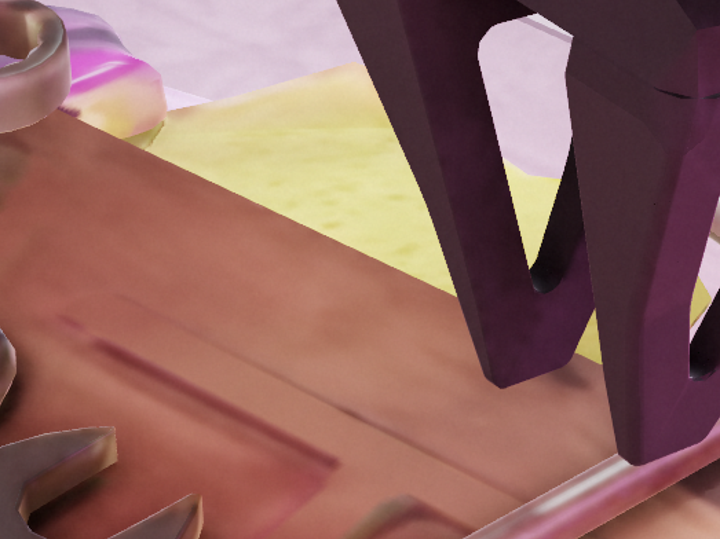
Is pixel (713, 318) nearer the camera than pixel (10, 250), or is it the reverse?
Pixel (713, 318).

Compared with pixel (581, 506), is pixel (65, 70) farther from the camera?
Yep.

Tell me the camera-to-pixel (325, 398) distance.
47.5 cm.

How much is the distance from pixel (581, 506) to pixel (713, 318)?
3.9 cm.

